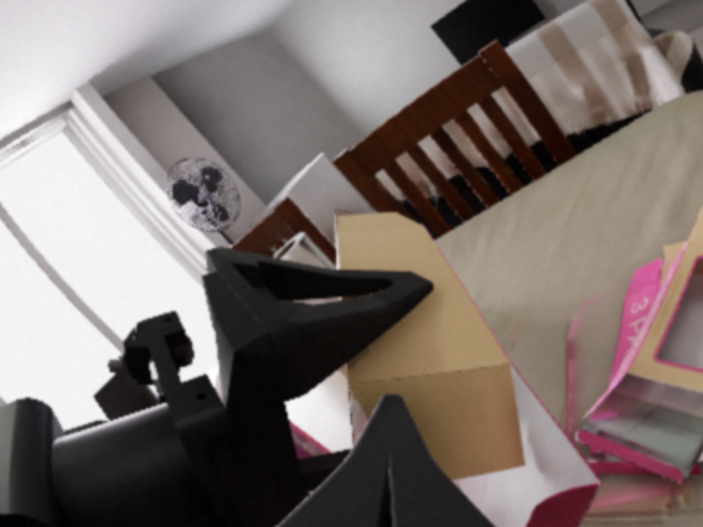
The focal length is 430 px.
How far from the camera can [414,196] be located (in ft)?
2.867

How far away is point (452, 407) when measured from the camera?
0.108 metres

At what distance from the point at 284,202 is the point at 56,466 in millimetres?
916

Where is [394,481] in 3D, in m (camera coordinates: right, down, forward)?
(0.006, 0.034, 0.061)

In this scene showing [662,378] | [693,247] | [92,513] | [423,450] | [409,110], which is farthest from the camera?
[409,110]

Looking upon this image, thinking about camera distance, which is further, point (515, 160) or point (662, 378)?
point (515, 160)

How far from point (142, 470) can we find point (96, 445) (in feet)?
0.063

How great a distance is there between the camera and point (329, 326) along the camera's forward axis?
4.17 inches

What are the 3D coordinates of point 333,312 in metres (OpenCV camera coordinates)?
(-0.005, 0.013, 0.113)

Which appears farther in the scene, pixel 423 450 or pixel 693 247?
pixel 693 247

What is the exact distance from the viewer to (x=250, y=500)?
0.106 meters

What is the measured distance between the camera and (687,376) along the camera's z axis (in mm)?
188

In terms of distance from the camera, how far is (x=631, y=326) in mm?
297

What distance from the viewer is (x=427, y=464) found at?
6.5 cm

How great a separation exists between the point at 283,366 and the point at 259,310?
0.015 metres

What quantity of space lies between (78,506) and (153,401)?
2.933ft

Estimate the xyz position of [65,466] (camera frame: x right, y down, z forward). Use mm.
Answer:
(-88, 61, 99)

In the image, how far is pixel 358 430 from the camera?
0.209 m

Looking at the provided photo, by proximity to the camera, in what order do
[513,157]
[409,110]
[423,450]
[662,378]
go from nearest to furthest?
[423,450] → [662,378] → [409,110] → [513,157]

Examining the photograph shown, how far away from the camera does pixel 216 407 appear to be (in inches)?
3.77

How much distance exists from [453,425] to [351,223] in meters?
0.145

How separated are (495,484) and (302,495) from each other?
0.212 feet

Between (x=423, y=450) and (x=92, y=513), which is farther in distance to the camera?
(x=92, y=513)
